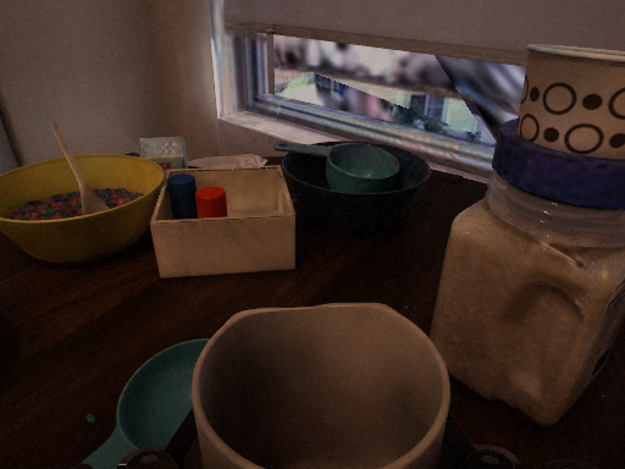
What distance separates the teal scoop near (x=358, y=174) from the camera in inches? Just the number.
23.7

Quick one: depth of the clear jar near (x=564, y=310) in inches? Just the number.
10.2

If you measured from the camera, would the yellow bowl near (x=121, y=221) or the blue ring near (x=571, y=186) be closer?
blue ring

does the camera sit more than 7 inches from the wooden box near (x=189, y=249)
yes

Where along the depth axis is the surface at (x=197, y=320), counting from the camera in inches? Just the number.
14.9

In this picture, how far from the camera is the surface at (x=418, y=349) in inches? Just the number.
6.1

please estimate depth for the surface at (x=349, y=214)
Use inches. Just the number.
18.8

